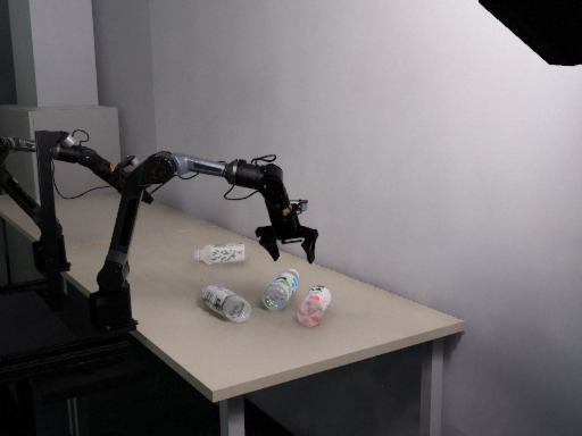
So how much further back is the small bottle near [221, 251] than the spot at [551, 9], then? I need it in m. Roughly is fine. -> 1.5 meters
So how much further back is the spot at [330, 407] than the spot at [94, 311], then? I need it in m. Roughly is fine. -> 0.7 meters
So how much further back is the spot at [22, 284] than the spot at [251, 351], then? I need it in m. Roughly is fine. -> 0.6 meters
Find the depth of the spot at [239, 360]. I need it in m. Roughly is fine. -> 1.5 meters
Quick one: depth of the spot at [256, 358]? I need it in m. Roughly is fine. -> 1.5 meters
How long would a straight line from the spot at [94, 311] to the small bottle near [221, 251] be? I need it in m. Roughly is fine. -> 0.7 meters
